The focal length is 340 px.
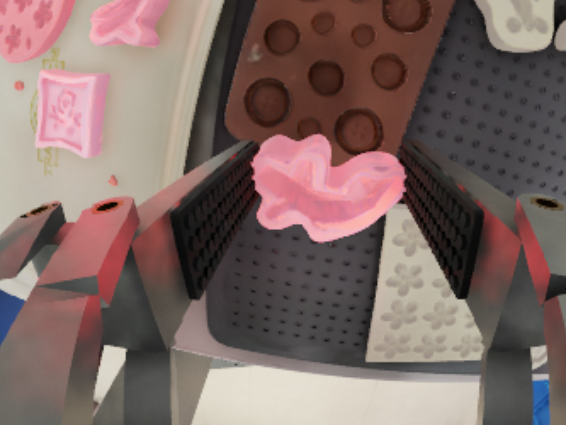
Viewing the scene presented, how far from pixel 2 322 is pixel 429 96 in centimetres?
179.8

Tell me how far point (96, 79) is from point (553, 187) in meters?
0.33

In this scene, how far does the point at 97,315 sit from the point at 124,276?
2.3 centimetres

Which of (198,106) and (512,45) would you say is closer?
(512,45)

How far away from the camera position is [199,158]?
225mm

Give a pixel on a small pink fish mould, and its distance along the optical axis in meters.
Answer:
(315, 203), 0.133 meters

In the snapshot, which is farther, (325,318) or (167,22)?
(325,318)

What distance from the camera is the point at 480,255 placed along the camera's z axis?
0.06m

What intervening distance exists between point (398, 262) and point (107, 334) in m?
0.20

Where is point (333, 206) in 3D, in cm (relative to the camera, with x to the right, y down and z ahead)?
(2.0, -0.2, 13.1)

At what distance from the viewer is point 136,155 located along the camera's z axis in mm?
227

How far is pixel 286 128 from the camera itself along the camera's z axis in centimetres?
20.0

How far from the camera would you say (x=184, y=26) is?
0.19m

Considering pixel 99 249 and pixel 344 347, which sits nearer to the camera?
pixel 99 249

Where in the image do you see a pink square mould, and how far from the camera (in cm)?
[77,126], 21.3 cm

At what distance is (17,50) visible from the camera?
19.0 cm

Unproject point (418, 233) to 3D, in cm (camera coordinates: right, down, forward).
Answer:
(9.0, 1.4, 21.1)

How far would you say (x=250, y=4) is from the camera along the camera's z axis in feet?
0.59

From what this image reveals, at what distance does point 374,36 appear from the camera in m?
0.17
